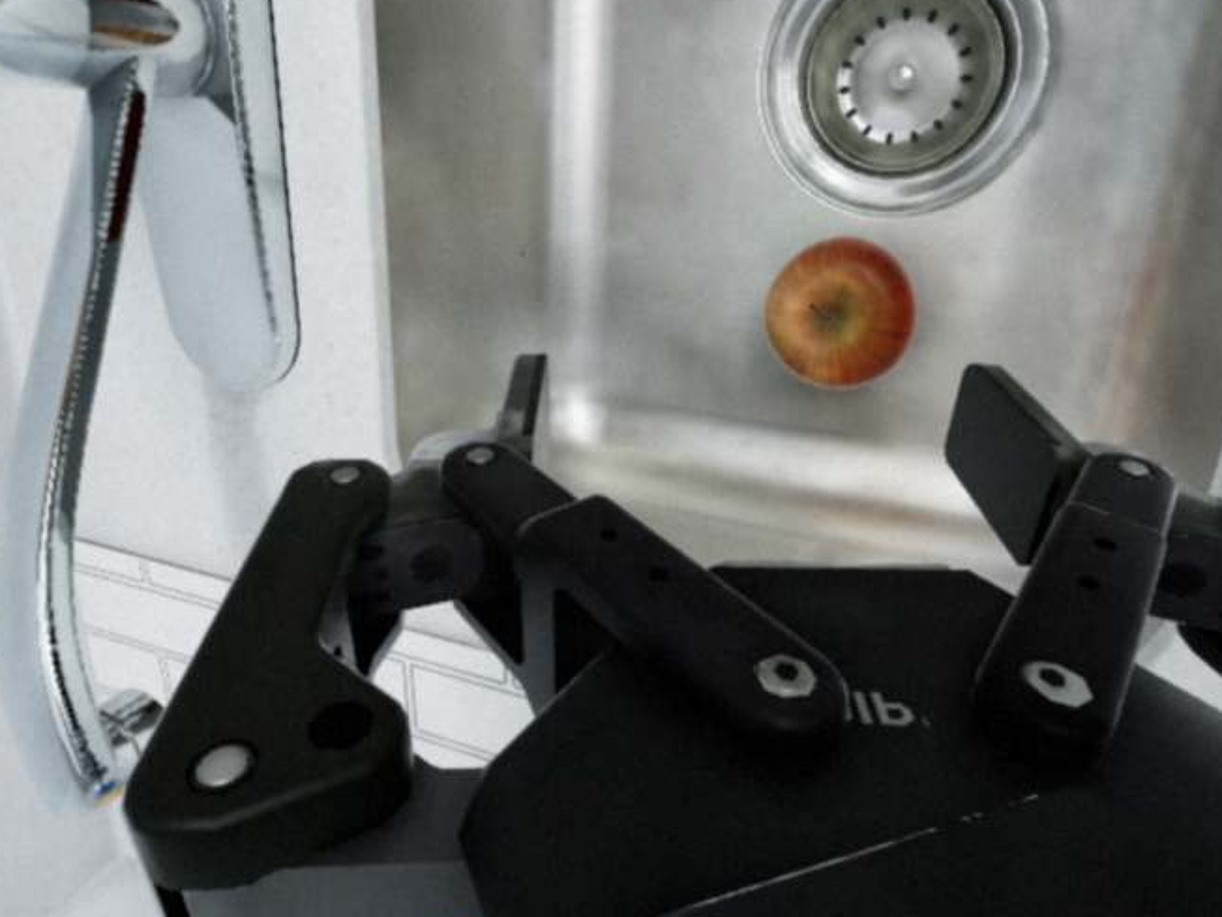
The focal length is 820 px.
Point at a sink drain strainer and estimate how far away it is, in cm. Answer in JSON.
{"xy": [866, 60], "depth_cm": 37.4}
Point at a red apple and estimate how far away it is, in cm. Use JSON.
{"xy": [836, 284], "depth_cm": 32.8}
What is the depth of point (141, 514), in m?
0.39
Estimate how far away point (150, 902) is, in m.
0.50
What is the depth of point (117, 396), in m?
0.37
